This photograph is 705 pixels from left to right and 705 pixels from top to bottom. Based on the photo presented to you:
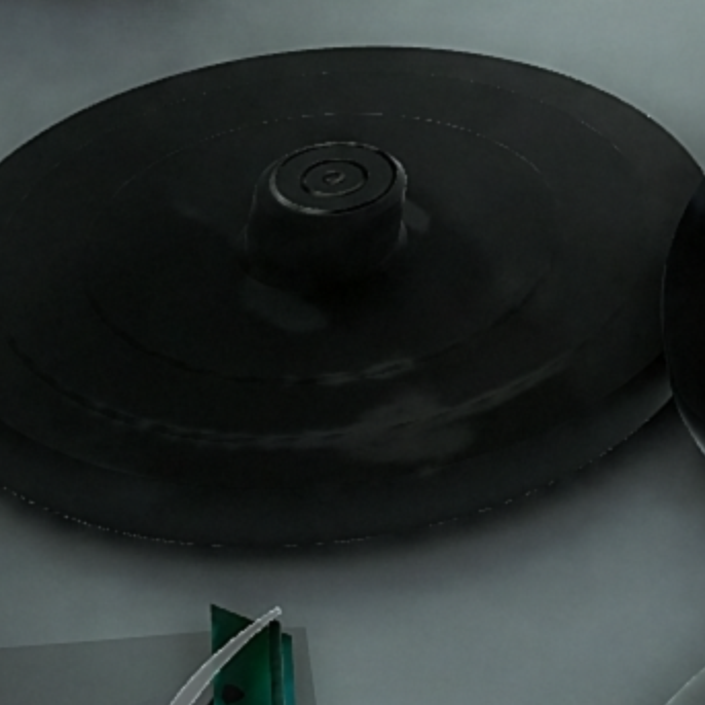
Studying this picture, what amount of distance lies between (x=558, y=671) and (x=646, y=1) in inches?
8.22

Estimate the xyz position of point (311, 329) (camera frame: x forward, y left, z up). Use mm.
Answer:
(1131, 8, 4)

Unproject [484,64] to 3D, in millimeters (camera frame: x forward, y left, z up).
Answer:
(1196, -26, 56)

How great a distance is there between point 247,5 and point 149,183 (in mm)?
94

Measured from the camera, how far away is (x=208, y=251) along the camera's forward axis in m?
1.152

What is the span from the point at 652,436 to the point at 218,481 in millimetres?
84

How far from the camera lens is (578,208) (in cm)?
115.2

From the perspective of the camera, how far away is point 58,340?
1.137m

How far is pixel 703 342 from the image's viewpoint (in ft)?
3.654

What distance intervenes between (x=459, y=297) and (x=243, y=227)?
48 mm

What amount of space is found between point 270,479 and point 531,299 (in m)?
0.065

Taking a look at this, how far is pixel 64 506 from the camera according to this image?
3.674ft

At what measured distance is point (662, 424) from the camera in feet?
3.716

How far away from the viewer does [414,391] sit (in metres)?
1.116

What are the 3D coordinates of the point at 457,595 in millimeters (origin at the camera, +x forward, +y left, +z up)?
(1098, -19, -44)

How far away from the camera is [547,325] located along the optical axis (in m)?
1.127

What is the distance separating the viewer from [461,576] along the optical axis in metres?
1.102

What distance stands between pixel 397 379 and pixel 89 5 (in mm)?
171
